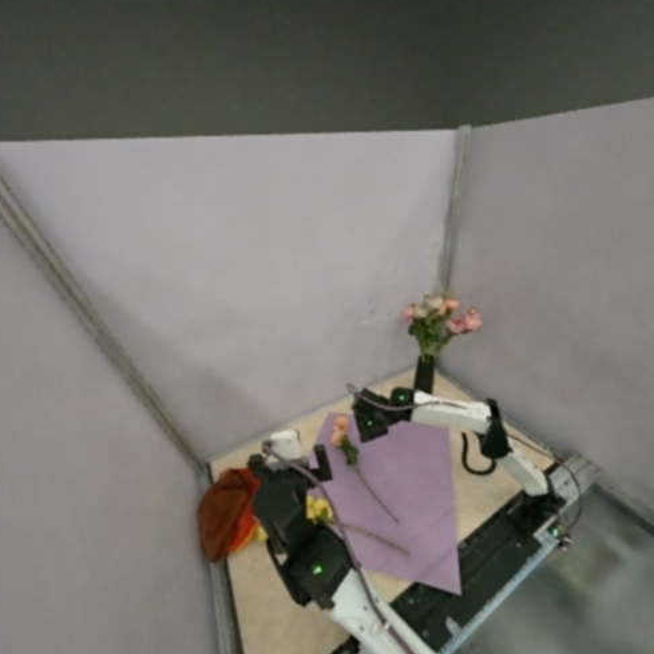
Depth to the surface at (357, 614), please. Give it in centimetres. Round it. Answer in a sentence. I'd say 27 cm.
Kindly provide the distance between the surface at (599, 603) and the pink peony spray at pixel (455, 329). Give it in centimetres. Round it. Answer in a sentence. They're about 84 cm apart.
distance from camera to the peach peony spray at pixel (344, 442)? Give it in centimetres. Round it. Answer in a sentence. It's roughly 94 cm from the lens.
